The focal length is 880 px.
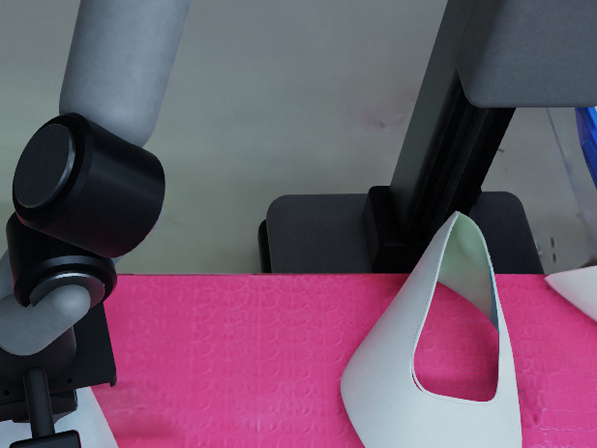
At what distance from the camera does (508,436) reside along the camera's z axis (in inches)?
25.75

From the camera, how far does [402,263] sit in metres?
1.438

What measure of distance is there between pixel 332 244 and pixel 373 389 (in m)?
0.822

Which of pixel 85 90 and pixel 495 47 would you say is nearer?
pixel 85 90

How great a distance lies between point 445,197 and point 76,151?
93.3 cm

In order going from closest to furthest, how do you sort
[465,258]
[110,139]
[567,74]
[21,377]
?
[110,139], [21,377], [465,258], [567,74]

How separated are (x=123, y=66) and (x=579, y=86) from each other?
65.9 cm

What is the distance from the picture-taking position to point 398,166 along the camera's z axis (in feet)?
4.580

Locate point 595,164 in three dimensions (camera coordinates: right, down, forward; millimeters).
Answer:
(369, -73, 1106)

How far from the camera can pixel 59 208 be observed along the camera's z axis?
432 millimetres

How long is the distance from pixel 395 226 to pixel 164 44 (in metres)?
0.972

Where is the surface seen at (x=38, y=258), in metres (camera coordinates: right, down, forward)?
(-0.142, 0.019, 0.474)

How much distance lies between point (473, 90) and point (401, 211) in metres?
0.423

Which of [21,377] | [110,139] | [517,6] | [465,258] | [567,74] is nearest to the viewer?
[110,139]

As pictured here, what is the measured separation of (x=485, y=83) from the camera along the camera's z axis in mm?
965

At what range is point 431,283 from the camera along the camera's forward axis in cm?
69.7

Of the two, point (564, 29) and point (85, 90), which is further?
point (564, 29)

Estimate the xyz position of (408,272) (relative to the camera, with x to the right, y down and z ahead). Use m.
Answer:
(0.183, 0.081, 1.461)

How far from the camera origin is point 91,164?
1.418 ft

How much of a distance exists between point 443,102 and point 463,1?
13.7cm

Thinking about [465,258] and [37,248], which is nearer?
[37,248]

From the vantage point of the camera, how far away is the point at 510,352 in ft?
2.287

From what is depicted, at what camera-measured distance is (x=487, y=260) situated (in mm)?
713
